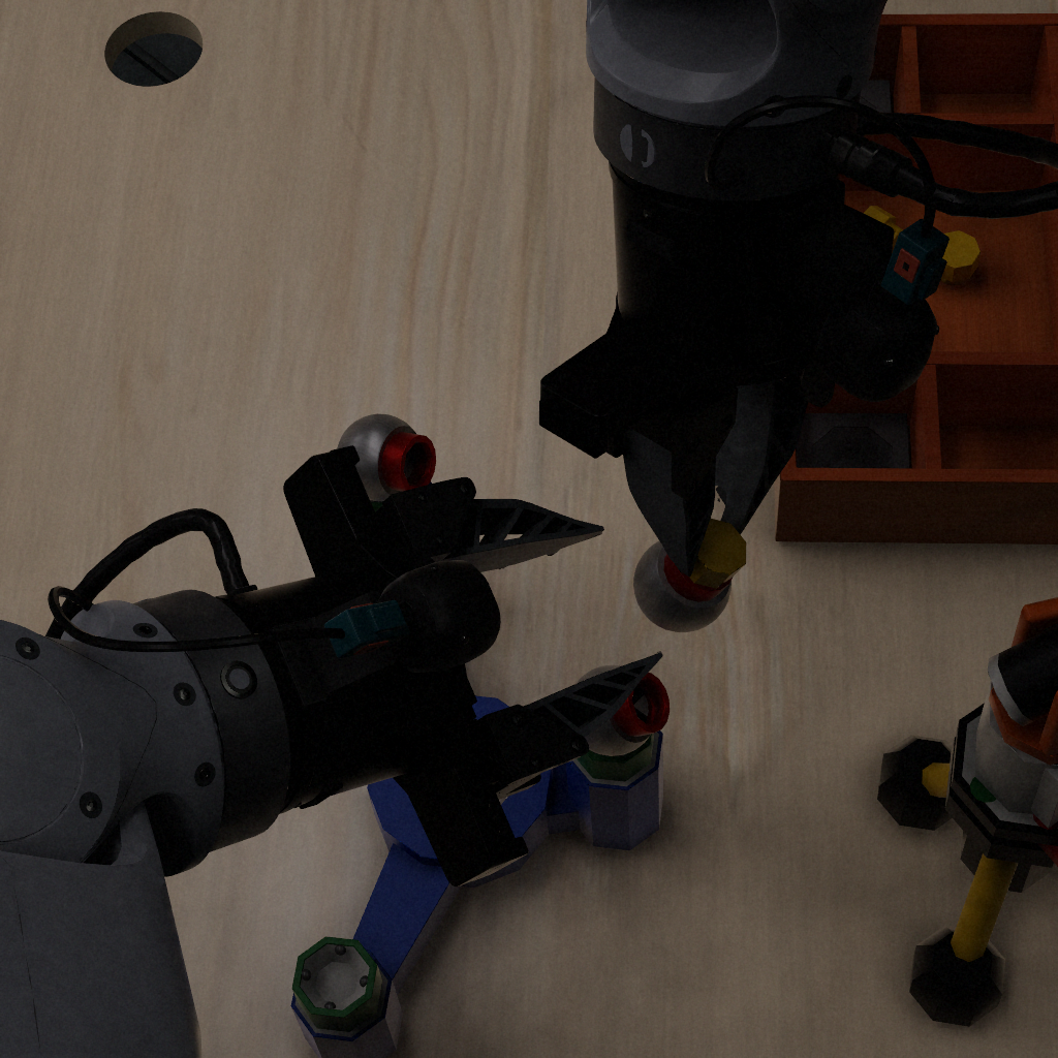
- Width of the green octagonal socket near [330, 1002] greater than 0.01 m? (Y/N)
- Y
